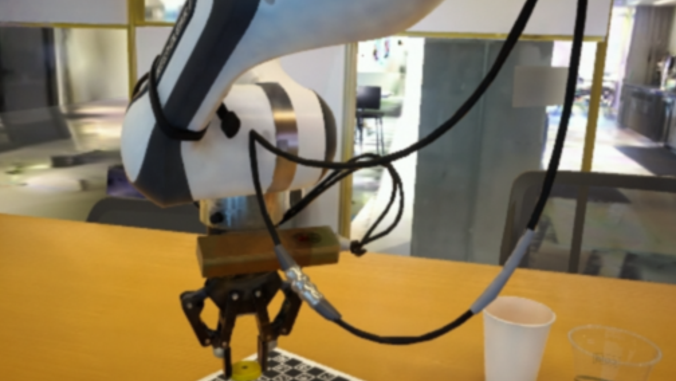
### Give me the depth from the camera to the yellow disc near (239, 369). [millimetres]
roughly 691 mm

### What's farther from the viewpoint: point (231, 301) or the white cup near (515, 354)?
the white cup near (515, 354)

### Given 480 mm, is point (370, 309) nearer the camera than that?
no

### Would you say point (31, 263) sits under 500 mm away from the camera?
no

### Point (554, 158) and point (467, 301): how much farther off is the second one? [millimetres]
roughly 743 mm

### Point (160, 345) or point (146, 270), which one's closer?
point (160, 345)

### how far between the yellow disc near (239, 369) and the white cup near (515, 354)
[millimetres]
roughly 331 mm

